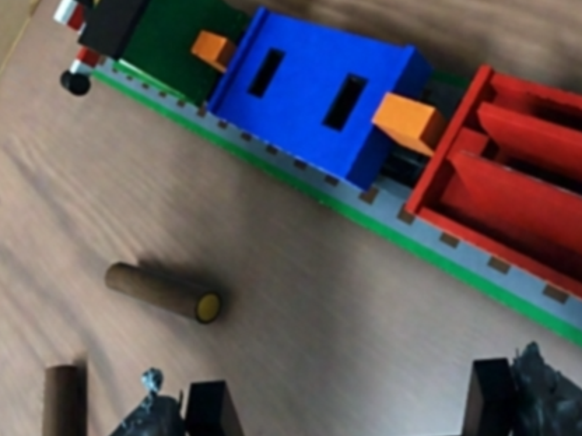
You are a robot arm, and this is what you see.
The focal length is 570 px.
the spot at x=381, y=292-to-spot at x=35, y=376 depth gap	15 centimetres
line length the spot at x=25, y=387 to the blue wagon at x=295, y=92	29 centimetres
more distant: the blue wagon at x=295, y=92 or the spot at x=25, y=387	The spot at x=25, y=387
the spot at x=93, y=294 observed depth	38 centimetres
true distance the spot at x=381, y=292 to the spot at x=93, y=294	22 centimetres
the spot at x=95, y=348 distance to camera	37 centimetres
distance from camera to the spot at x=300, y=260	28 centimetres
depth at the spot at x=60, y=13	43 centimetres
